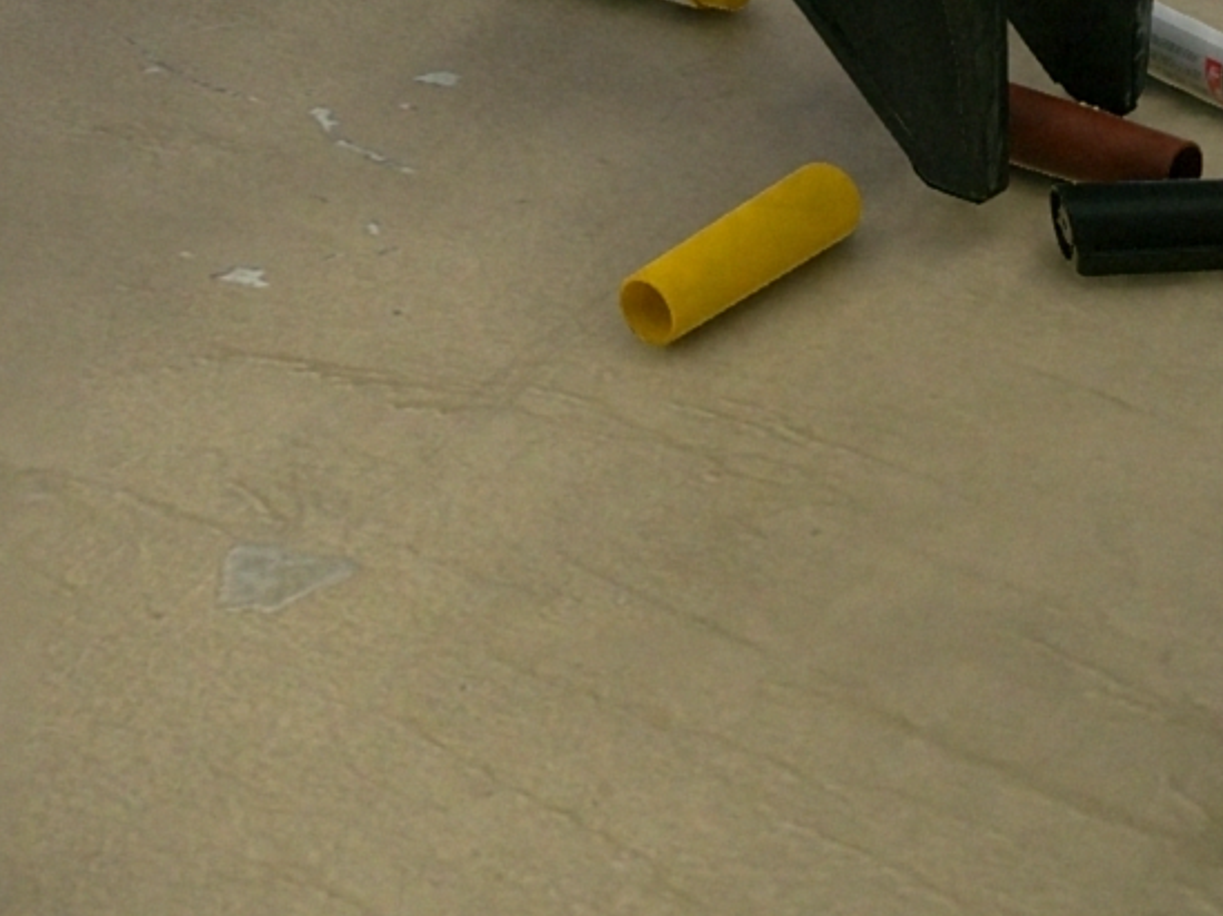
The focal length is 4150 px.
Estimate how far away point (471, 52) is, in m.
0.679
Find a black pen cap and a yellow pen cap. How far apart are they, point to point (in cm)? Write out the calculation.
Black pen cap: pixel (1161, 244), depth ≈ 59.7 cm
Yellow pen cap: pixel (696, 293), depth ≈ 58.5 cm
Offset in the image plane ≈ 6.7 cm
Depth offset = 59.7 − 58.5 = 1.2 cm
Total distance = √(offset in the image plane² + depth offset²) = √(6.7² + 1.2²) = 6.8 cm
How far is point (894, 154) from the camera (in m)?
0.639
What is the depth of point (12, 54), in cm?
68.6
